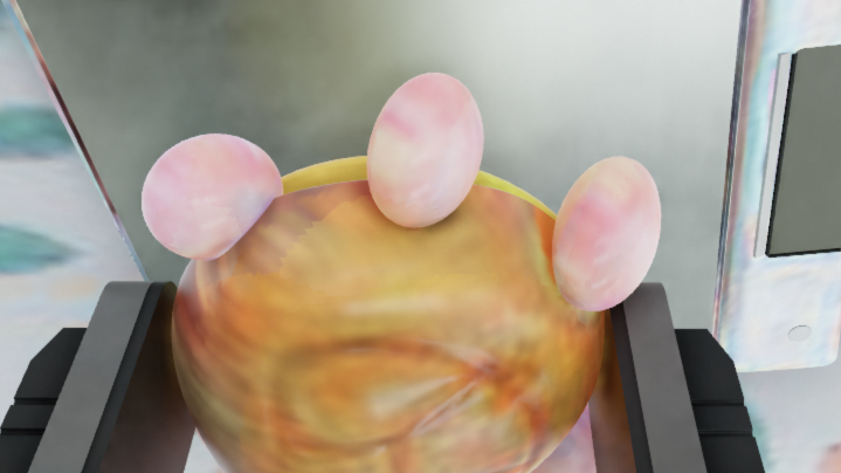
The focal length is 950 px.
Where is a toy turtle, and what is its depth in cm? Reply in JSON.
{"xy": [453, 321], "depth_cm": 9.2}
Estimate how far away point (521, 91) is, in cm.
13.5
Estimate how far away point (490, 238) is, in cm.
9.3
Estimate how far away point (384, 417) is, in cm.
9.4
